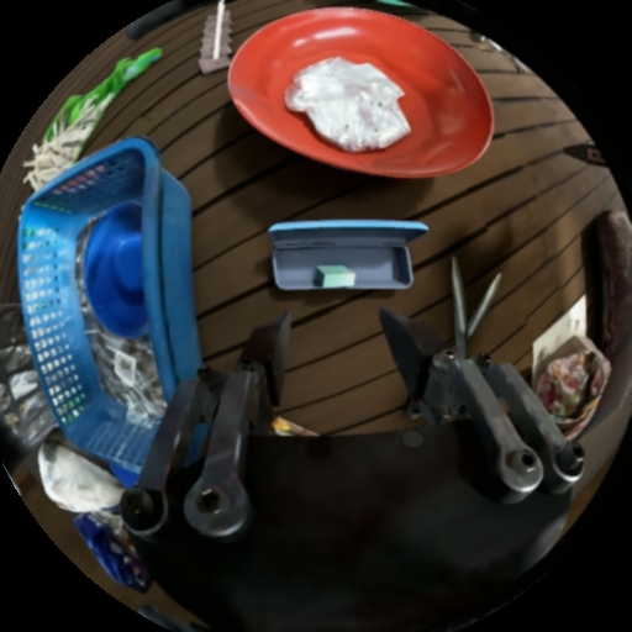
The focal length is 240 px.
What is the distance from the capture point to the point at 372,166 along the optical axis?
0.730 feet

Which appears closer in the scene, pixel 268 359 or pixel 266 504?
pixel 266 504

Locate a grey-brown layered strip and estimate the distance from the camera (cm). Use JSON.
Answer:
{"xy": [209, 67], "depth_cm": 19.4}

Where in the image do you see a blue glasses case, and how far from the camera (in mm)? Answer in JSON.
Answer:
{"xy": [377, 267], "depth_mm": 276}

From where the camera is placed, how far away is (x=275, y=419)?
0.33 metres

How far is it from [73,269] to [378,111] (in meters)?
0.52

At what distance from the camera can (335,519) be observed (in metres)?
0.03

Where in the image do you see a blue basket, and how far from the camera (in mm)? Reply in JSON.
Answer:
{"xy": [79, 200], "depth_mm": 188}

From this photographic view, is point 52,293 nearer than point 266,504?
No

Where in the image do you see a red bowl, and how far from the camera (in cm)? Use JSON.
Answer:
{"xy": [442, 96], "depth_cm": 19.0}

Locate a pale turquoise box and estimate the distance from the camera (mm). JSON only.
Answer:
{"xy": [328, 278], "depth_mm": 235}

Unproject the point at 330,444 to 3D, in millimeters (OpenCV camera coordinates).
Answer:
(3, 26, 44)

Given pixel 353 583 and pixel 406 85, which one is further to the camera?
pixel 406 85

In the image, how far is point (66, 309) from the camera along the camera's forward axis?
0.24 m

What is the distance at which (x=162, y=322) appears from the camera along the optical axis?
174 millimetres

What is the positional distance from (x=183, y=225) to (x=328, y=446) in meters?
0.27

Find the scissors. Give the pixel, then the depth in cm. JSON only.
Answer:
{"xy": [459, 298], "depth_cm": 28.3}

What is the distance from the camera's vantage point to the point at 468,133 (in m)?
0.18

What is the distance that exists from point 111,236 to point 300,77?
1.086ft

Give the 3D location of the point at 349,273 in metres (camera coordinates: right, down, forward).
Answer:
(0.034, -0.043, 0.237)

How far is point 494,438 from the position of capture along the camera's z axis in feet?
0.11

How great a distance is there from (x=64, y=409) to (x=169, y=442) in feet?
1.49

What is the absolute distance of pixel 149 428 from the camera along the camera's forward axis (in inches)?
11.43
